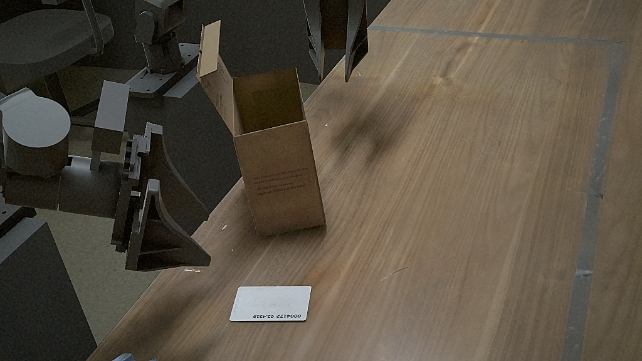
> Compute the depth of the cardboard packing box near x=284, y=153 in camera coordinates. [centimeters] No need to be exact. Reply in plain English.
The depth is 86 cm.
> Give the depth of the white card near x=297, y=299 relative to the camera. [centimeters] No need to be exact. Reply in plain English.
Roughly 82 cm from the viewpoint.
> Guess how far the point at x=173, y=244 is from the lens. [centimeters] No need to be exact. Reply in plain English.
Estimated at 74 cm.
> I'd like the distance from the camera to the point at x=127, y=151. [centimeters] No need to be exact. Reply in plain English.
73 cm or so.
> Relative to the camera, is the point at x=131, y=254 nearer than the point at x=431, y=5? (Y/N)
Y
> Distance from the white card near x=297, y=299 to the point at x=127, y=151? [centimeters] No need to be exact. Reply in plain English.
Estimated: 25 cm.
> Is the distance from the camera to the point at x=454, y=135 greater than the distance to the point at x=461, y=19? (Y/N)
N
